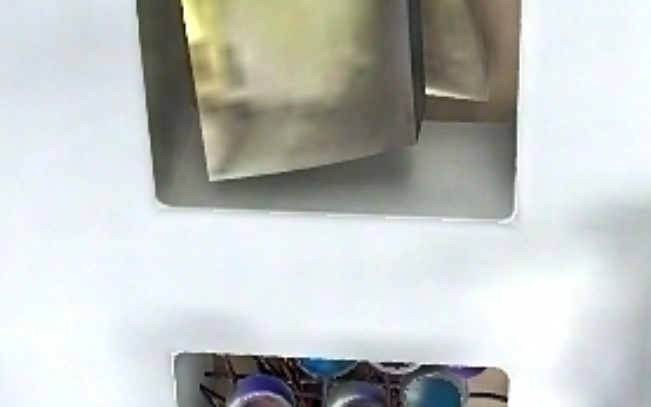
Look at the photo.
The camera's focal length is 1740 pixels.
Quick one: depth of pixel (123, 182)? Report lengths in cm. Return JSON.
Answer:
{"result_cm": 20}
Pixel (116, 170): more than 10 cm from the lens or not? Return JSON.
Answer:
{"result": true}
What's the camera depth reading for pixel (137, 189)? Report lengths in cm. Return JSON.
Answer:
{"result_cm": 20}
